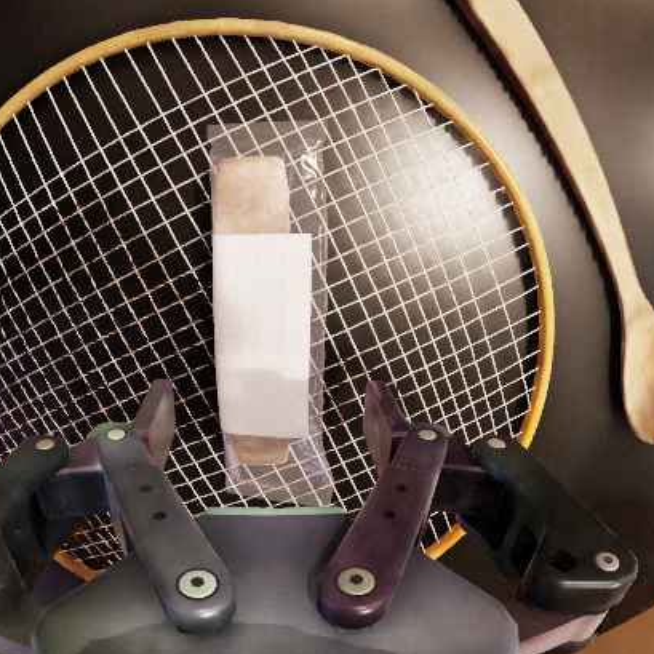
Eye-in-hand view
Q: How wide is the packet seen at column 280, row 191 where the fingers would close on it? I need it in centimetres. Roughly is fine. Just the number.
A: 4
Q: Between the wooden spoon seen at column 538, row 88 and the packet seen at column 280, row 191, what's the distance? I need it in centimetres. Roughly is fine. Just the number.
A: 12
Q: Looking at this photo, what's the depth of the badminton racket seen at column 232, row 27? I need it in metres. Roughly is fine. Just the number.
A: 0.14
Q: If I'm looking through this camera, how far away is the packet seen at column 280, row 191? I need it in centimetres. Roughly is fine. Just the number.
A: 14
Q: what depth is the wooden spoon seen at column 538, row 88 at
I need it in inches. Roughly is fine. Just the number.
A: 6
